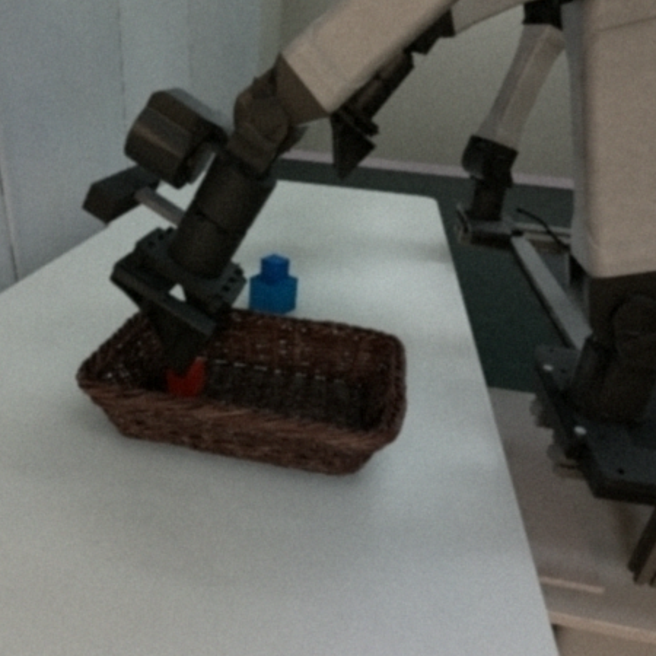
The distance of the dark brown woven basket at x=217, y=410 from the spot at x=602, y=639 is about 27 in.
The actual distance between the spot at x=162, y=284 and the spot at x=94, y=416 is close to 7 in.
From the look of it, the dark brown woven basket at x=217, y=410 is 18 in from the camera.
The straight-line distance between the spot at x=535, y=610 and the spot at x=91, y=45 is 41 in.
The spot at x=94, y=416 appears at a camera distance of 21 in.
In this image, the depth of the spot at x=432, y=250 is roughly 42 in.
Of the two, the spot at x=413, y=629 and the spot at x=91, y=45, the farther is the spot at x=91, y=45.
